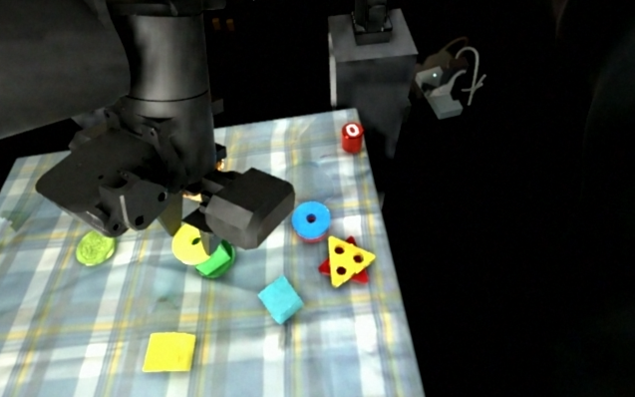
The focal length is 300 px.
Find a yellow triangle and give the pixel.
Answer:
(340, 259)

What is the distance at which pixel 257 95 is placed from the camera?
1.573m

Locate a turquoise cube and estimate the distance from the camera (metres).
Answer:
[281,301], 0.290 metres

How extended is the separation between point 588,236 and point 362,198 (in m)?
0.421

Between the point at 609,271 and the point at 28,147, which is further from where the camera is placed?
the point at 28,147

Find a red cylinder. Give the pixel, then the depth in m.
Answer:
(355,136), 0.381 m

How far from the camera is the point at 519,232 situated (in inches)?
43.64

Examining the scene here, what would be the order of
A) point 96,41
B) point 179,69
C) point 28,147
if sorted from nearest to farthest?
point 96,41
point 179,69
point 28,147

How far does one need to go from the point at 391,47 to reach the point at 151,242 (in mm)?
477

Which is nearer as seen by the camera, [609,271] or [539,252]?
[609,271]

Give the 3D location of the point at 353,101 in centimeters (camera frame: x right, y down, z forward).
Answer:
(7.0, -18.9, 58.4)

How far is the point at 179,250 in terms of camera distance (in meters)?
0.297

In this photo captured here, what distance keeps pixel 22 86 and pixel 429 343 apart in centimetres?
107.9

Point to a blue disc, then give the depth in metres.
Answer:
(323, 223), 0.342 metres

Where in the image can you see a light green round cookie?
[92,255]

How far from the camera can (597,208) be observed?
1.604 feet

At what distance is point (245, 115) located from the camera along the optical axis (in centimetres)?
117.1

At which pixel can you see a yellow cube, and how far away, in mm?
(173, 346), 277 mm

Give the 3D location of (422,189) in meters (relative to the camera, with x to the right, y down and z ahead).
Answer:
(0.426, -0.039, 1.228)

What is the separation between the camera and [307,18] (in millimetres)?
1893

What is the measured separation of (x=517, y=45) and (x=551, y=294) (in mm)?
1596

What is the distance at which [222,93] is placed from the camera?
1257 mm

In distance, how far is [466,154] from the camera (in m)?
1.297
